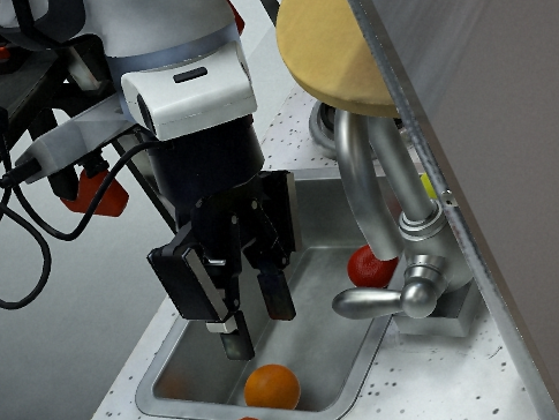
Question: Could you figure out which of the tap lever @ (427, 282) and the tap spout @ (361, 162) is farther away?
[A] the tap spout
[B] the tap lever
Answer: [B] the tap lever

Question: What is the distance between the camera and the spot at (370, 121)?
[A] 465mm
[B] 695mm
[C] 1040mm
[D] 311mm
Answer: [B] 695mm

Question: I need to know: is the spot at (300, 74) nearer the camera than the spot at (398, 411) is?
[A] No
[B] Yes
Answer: [B] Yes

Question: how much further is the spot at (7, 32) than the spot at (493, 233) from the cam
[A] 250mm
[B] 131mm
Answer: [A] 250mm

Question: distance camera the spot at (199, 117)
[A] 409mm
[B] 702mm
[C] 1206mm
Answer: [B] 702mm

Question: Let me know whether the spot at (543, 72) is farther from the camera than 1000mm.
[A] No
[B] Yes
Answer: [A] No

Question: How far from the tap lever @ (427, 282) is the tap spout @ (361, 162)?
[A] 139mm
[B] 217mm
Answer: [A] 139mm

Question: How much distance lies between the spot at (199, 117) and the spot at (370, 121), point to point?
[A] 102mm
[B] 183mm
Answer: [A] 102mm

